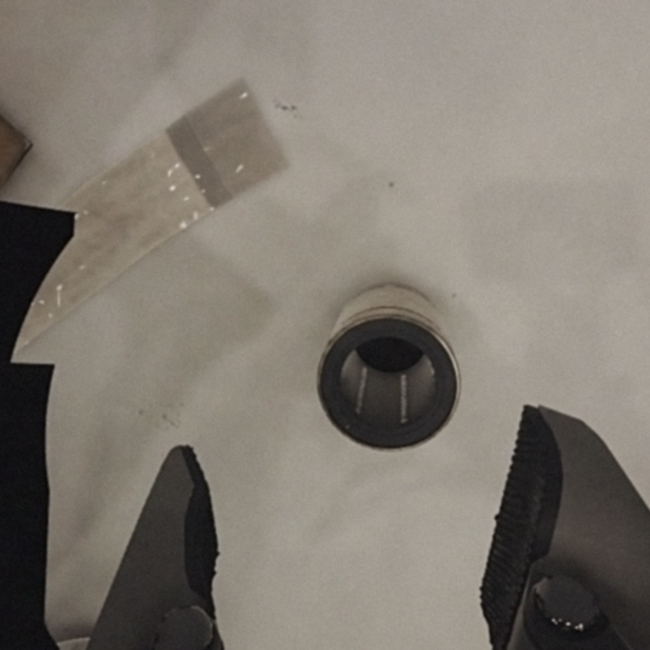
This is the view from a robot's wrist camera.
You're trying to reach the metal cylinder linear bearing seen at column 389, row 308. Move left or right? right
Point column 495, row 478 sits on which side of the fingers, left or right? Looks like right.
What is the depth gap between the gripper fingertips and the metal cylinder linear bearing, along the approach direction only? Roughly 80 millimetres.
in gripper frame, up/down to point column 495, row 478? Move 128 millimetres down.
